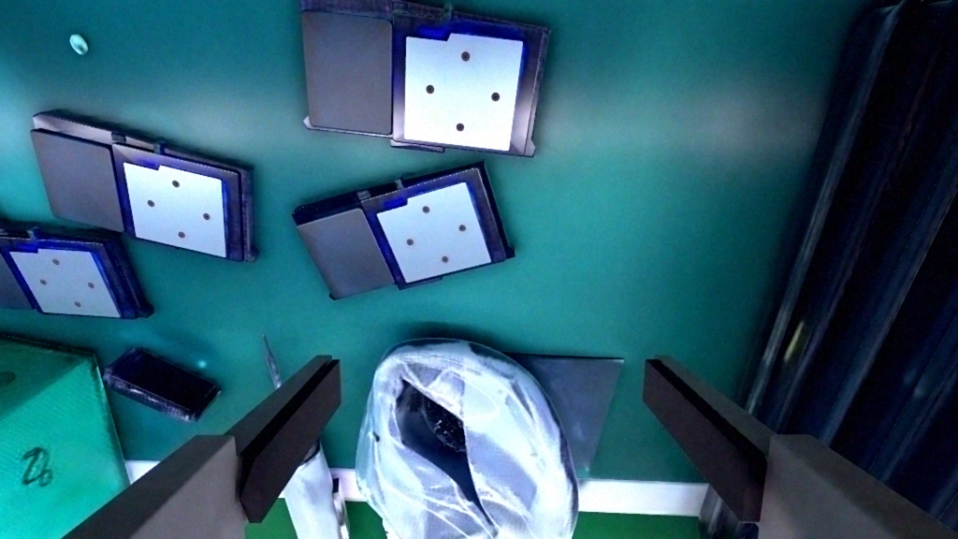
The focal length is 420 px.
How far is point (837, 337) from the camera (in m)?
0.201
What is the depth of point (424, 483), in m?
0.285
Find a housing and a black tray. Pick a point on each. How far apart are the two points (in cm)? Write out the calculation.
Housing: at (445, 212), depth ≈ 23.8 cm
Black tray: at (900, 244), depth ≈ 16.8 cm
Difference across the image ≈ 18.8 cm
Depth difference = 23.8 − 16.8 = 7.0 cm
Straight-line distance = √(difference across the image² + depth difference²) = √(18.8² + 7.0²) = 20.1 cm
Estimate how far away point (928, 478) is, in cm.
15.4
